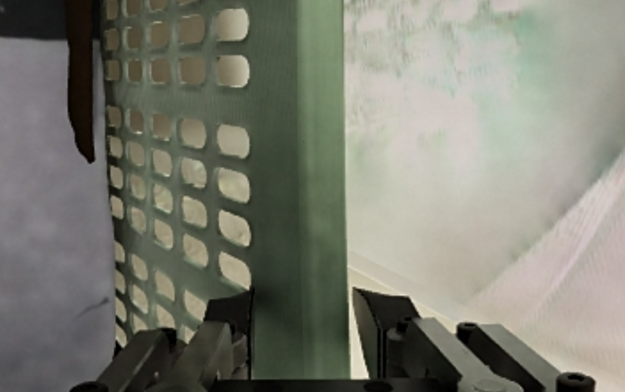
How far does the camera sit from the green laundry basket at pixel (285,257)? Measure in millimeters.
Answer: 219
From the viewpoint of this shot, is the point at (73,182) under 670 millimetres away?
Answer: yes
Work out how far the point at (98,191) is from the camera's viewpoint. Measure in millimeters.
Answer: 340
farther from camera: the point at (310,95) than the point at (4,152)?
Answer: no
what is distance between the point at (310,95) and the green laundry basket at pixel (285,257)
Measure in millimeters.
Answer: 48
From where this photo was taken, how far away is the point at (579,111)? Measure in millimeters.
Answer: 302
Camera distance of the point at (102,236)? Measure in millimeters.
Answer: 341
